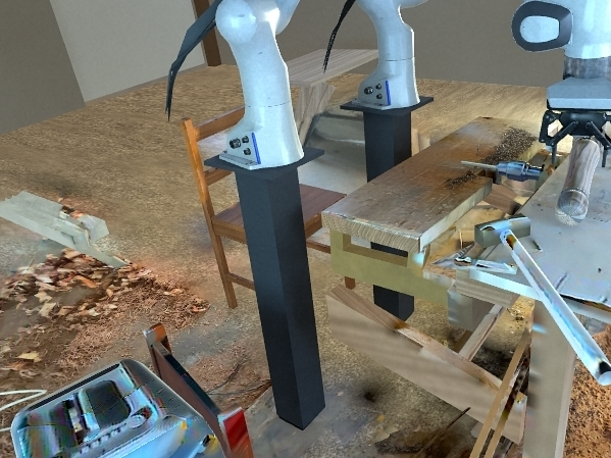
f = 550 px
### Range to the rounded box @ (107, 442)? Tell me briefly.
101.5 cm.

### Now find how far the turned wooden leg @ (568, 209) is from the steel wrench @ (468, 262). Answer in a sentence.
The distance is about 22.6 cm.

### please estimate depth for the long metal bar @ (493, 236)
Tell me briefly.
Depth: 100.0 cm.

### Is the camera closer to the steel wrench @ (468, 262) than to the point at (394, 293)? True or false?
true

